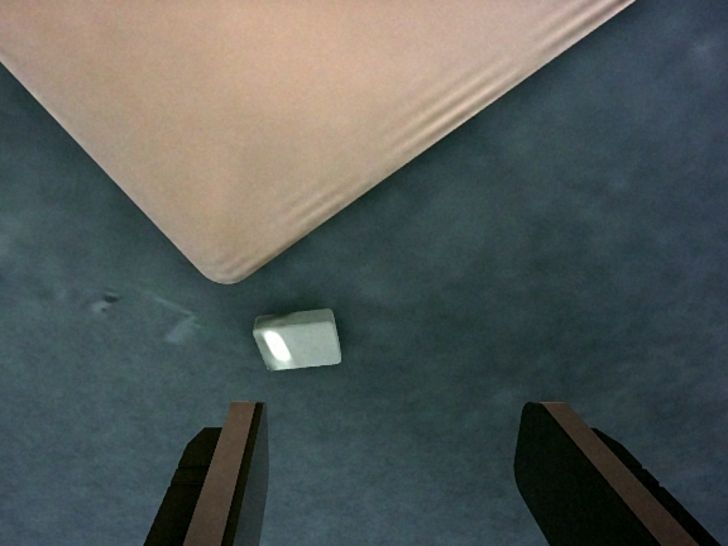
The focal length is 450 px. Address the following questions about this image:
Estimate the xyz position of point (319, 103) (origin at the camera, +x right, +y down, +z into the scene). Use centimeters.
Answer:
(-1.2, -4.5, 12.0)

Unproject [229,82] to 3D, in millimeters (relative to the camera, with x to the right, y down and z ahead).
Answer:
(-35, -50, 114)

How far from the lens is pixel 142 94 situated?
113mm

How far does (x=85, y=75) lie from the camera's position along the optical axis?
109mm

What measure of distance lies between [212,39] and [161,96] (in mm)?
20

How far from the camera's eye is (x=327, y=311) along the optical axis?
0.540 ft

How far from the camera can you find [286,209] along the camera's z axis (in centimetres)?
13.3

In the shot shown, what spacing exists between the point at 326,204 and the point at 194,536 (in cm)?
9.5

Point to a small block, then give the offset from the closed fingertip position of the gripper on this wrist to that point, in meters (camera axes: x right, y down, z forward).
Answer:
[290,333], offset (-0.033, -0.015, 0.063)

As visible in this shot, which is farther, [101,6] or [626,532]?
[101,6]

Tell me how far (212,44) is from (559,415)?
115 mm

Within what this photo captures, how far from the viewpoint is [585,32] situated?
0.398ft

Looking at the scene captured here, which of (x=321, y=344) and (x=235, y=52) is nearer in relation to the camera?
(x=235, y=52)

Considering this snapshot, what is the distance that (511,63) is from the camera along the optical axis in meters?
0.122

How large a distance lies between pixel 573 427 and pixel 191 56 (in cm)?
12.0

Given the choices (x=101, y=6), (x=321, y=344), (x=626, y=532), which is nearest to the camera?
(x=626, y=532)

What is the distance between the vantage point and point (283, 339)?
6.28 inches

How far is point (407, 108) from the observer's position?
4.86 inches
